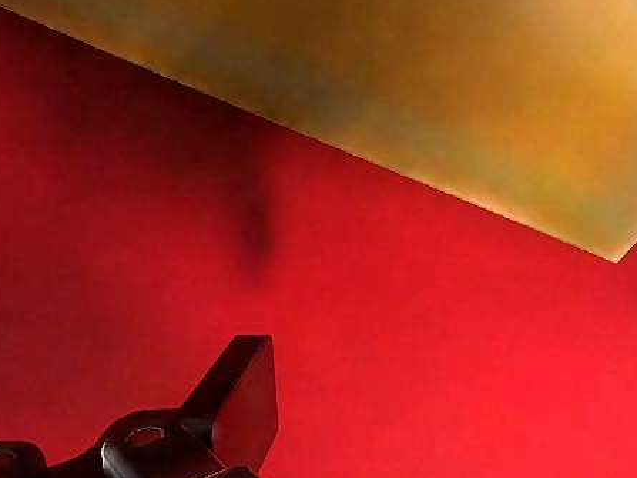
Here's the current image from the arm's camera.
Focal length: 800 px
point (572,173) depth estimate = 0.156 m.
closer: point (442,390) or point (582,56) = Point (582,56).
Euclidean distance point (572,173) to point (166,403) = 0.129 m.
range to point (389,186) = 0.179 m.
